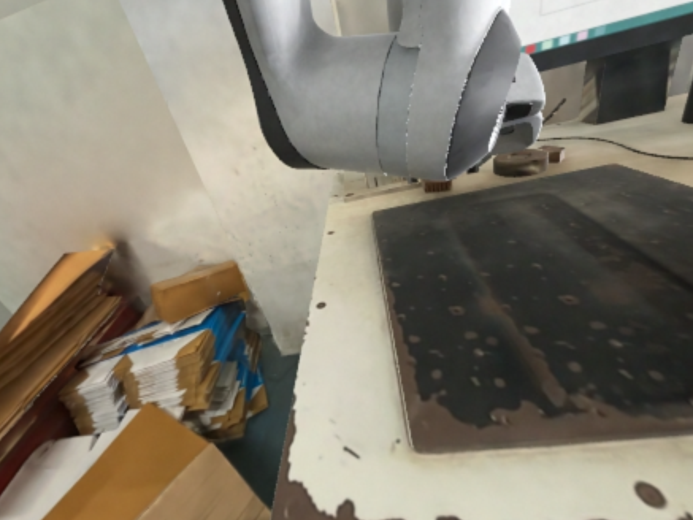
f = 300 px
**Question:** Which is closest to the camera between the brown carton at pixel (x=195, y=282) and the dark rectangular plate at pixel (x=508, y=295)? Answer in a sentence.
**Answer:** That would be the dark rectangular plate.

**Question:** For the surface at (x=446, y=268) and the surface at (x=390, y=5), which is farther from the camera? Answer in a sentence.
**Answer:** The surface at (x=446, y=268) lies farther out.

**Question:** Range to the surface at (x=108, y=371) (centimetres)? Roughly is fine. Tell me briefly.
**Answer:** Roughly 95cm.

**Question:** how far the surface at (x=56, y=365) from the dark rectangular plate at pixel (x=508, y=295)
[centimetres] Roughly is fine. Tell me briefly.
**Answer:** Straight line: 126cm.

